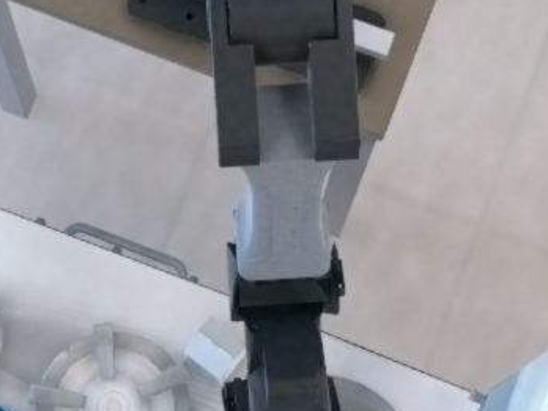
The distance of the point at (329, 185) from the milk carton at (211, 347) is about 0.4 m.
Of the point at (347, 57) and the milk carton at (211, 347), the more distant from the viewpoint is the milk carton at (211, 347).
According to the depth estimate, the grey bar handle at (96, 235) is 2.1 m from the camera.
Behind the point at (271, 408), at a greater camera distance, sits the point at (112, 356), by 0.3 m.
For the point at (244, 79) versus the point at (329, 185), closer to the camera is the point at (244, 79).
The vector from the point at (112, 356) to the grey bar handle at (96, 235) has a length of 0.2 m.
